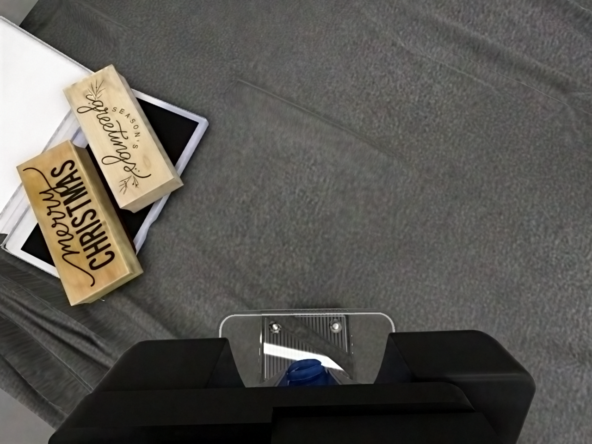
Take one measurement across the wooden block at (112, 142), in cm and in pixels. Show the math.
True size ~ 5.5 cm
Edge pixels: (93, 153), (149, 123)
Size in pixels = sqrt((149 - 93)**2 + (153 - 123)**2) = 64 px
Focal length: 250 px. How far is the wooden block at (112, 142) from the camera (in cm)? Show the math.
Distance from the camera = focal length * true size / size in pixels = 250 * 5.5 / 64 = 21.5 cm
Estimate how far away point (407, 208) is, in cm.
23.2
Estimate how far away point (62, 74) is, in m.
0.251
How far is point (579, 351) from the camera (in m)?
0.206
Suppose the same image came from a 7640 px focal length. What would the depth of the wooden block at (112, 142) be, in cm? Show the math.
Distance from the camera = focal length * true size / size in pixels = 7640 * 5.5 / 64 = 656.6 cm
